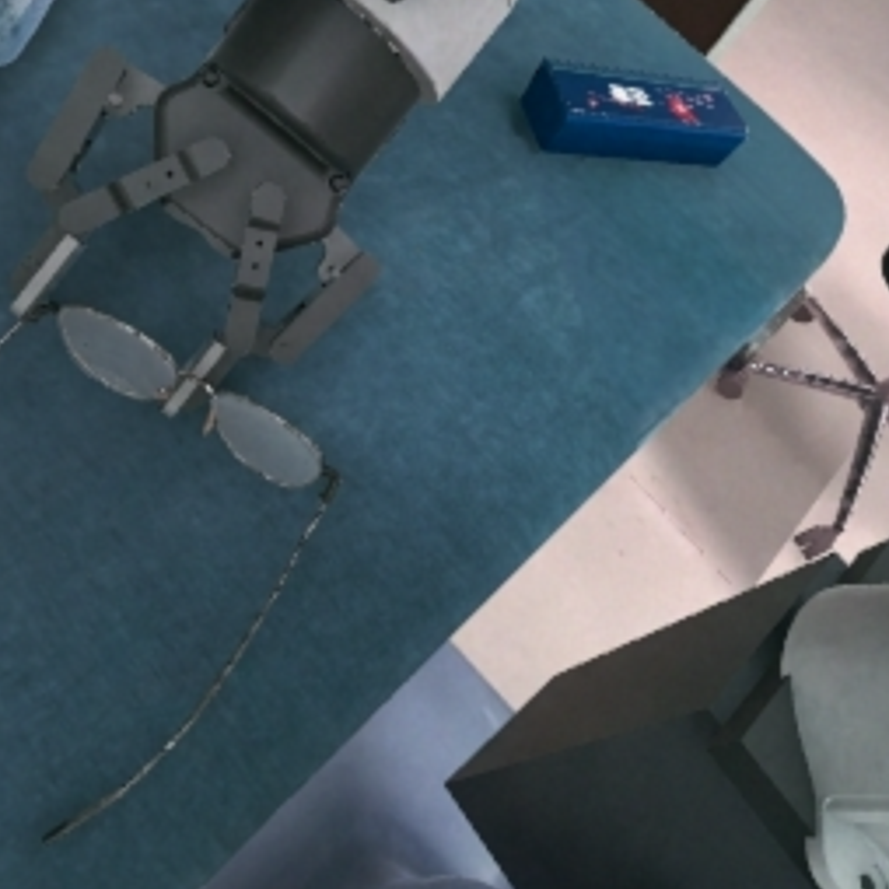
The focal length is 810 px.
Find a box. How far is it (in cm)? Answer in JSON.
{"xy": [680, 117], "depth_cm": 57.1}
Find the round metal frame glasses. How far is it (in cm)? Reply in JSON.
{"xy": [127, 358], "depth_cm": 33.4}
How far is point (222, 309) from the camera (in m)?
0.40
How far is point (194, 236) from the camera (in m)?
0.42
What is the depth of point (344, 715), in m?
0.32
